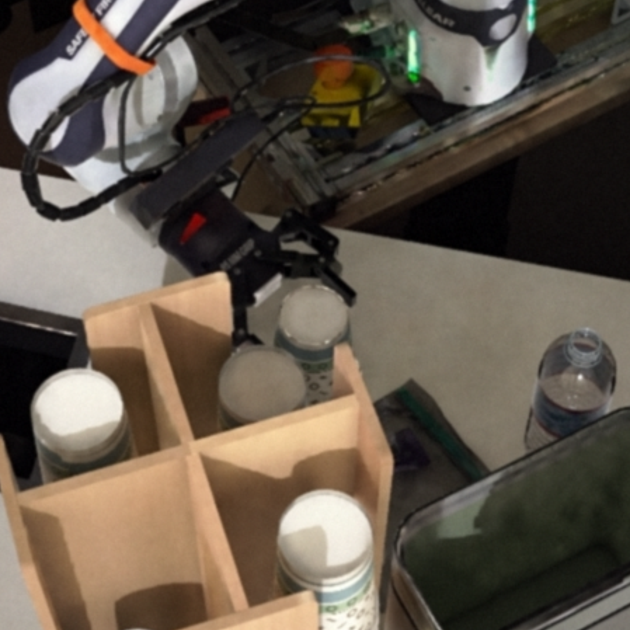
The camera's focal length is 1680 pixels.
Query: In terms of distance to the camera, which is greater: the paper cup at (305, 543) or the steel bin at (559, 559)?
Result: the steel bin
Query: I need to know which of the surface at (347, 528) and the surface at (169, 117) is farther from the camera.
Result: the surface at (169, 117)
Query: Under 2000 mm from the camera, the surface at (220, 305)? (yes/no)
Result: yes
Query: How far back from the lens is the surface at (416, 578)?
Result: 1325 mm
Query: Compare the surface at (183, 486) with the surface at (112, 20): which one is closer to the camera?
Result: the surface at (183, 486)
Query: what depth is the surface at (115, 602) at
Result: 1140 mm
